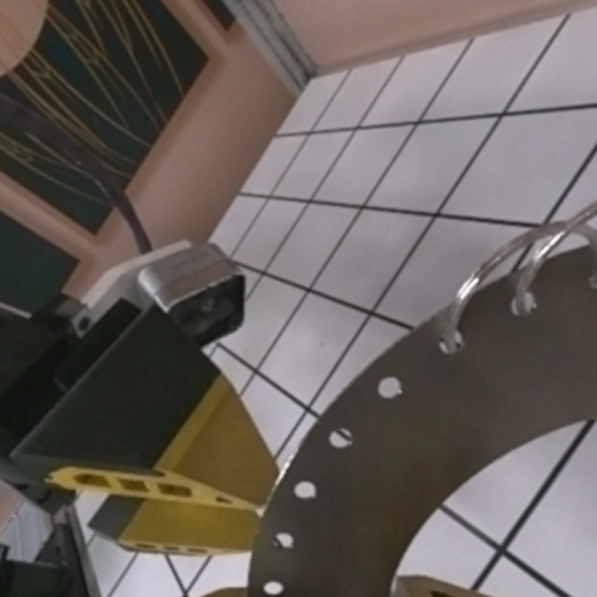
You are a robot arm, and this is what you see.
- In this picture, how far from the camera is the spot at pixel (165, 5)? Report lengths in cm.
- 74 centimeters
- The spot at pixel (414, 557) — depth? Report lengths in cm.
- 24 centimeters
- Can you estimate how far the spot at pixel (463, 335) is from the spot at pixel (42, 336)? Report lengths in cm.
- 13 centimeters
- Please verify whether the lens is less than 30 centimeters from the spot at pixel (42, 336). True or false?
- true
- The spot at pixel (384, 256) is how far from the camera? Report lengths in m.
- 0.42 meters
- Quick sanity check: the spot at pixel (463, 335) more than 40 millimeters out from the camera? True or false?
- true
